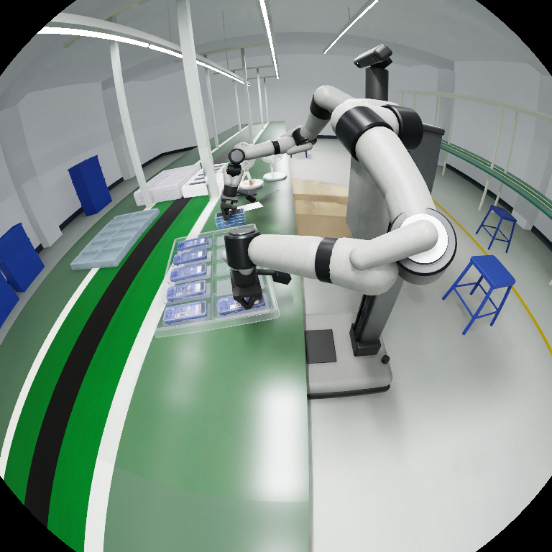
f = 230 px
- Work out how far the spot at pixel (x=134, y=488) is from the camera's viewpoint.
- Roughly 27.1cm
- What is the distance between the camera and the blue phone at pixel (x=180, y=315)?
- Roughly 61.1cm
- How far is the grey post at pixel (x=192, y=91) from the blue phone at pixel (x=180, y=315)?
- Roughly 102.6cm
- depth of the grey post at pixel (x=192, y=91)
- Roughly 83.2cm
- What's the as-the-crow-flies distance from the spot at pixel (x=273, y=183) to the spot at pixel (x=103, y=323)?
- Roughly 116.8cm
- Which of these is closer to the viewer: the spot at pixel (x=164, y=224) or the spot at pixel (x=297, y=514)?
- The spot at pixel (x=297, y=514)
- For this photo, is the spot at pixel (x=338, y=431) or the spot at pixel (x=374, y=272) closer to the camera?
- The spot at pixel (x=374, y=272)
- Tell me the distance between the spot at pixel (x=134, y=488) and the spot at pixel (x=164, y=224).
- Roughly 108.6cm
